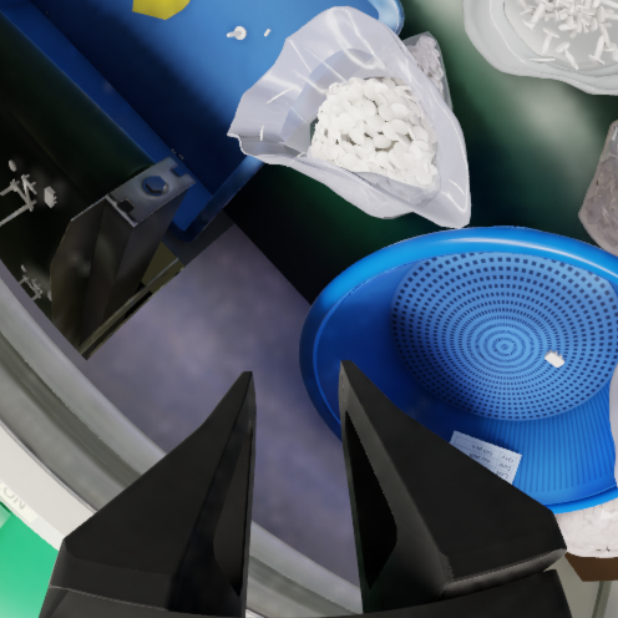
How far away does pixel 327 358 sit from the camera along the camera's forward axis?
41.2 cm

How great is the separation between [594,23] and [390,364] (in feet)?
1.46

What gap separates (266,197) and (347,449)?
1.381ft

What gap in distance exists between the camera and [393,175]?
253 mm

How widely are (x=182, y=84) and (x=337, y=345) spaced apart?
365 millimetres

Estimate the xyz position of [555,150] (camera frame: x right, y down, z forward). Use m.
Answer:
(0.224, -0.139, 0.275)

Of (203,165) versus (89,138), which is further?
(203,165)

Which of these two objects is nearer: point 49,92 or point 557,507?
point 49,92

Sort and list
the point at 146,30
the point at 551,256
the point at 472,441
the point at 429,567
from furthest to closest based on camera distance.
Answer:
the point at 472,441, the point at 146,30, the point at 551,256, the point at 429,567

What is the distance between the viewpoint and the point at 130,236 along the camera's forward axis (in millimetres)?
311

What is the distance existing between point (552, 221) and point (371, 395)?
0.34 m

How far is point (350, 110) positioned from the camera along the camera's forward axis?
0.23m

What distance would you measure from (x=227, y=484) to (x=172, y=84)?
48.4cm

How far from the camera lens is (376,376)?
485mm

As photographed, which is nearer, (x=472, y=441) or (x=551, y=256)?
(x=551, y=256)

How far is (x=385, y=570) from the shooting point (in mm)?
61

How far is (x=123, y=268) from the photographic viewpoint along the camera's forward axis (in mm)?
380

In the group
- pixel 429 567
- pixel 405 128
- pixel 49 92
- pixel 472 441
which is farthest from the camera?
pixel 472 441

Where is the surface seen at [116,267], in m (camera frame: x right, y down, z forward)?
(-0.200, -0.043, 0.362)

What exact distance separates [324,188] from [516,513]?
41.8 centimetres

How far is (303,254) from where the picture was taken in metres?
0.51

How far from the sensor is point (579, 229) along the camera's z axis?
1.008 feet

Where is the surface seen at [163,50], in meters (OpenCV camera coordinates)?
(-0.174, -0.317, 0.370)
